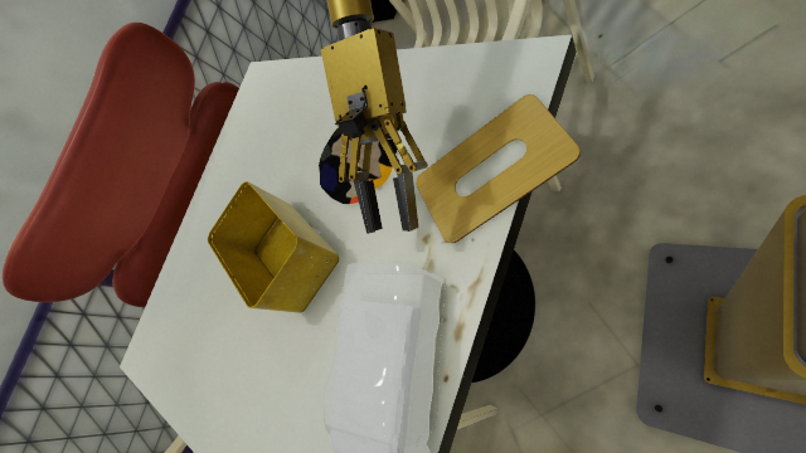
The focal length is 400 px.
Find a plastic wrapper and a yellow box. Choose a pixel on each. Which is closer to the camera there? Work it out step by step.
Plastic wrapper: pixel (370, 405), depth ≈ 44.0 cm
Yellow box: pixel (297, 254), depth ≈ 57.9 cm
Depths: 44.0 < 57.9
Closer to the camera: plastic wrapper
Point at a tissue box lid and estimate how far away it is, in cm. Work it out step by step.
Position in the image: (548, 152)
Edges: (429, 211), (559, 122)
Apparent span = √((559 - 429)² + (211 - 122)²) = 158 px
True span ≈ 20.7 cm
Distance from the camera = focal length · true span / apparent span = 400 · 20.7 / 158 = 52.4 cm
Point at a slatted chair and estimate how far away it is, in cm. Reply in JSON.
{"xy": [413, 20], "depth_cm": 128.2}
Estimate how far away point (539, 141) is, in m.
0.522
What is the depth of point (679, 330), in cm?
96.0
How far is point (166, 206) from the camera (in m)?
0.987
